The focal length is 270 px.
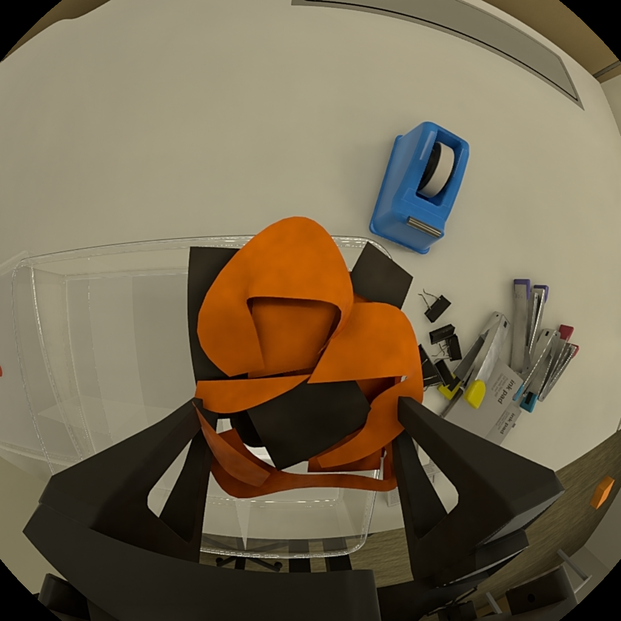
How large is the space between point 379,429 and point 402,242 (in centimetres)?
15.3

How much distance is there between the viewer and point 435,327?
0.217m

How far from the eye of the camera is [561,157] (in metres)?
0.210

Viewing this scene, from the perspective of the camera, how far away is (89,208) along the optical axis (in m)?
0.185

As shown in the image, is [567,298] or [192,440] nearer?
[192,440]

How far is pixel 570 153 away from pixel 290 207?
1.316 ft

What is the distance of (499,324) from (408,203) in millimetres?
136

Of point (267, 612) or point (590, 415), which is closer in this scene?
point (267, 612)

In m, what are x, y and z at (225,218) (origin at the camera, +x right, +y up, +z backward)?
(-0.066, 0.072, -0.197)

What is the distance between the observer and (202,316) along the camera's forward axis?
0.281ft

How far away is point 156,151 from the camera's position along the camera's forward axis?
0.609 ft

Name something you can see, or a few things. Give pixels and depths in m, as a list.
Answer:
- purple tipped stapler [524,300]: 0.203 m
- blue tape dispenser [435,182]: 0.157 m
- yellow tipped stapler [465,378]: 0.203 m

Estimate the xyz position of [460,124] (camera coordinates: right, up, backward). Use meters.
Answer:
(0.150, 0.186, -0.200)

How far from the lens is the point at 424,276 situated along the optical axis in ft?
0.695

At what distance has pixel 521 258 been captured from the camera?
21.7 cm

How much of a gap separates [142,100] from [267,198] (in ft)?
0.588

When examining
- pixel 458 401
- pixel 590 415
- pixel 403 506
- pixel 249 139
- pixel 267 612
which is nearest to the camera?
pixel 267 612

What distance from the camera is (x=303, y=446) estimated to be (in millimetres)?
100
